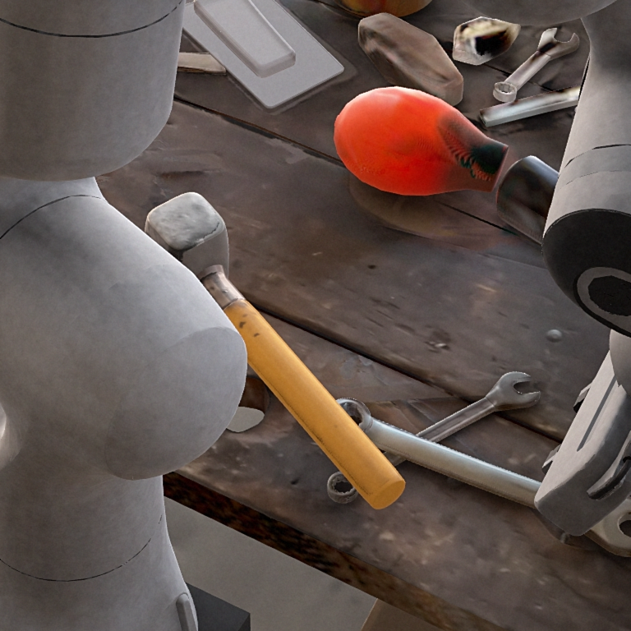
[request] Compute the norm of the vector from the yellow handled grey hammer located at (187,214) to the short metal strip located at (198,59). Use metres.
[reply] 0.28 metres.
[request] distance from camera to the plastic packaging located at (258,63) in metres?
[reply] 1.69 metres.
[request] What's the distance to the short metal strip located at (198,59) from the camera position in metres?
[reply] 1.71 metres.
[request] Looking at this photo, what's the depth of the surface at (511,81) in metres?
[reply] 1.69 metres.
[request] What depth would a depth sensor at the camera report for the small spanner located at (555,49) in metres?
[reply] 1.72 metres.
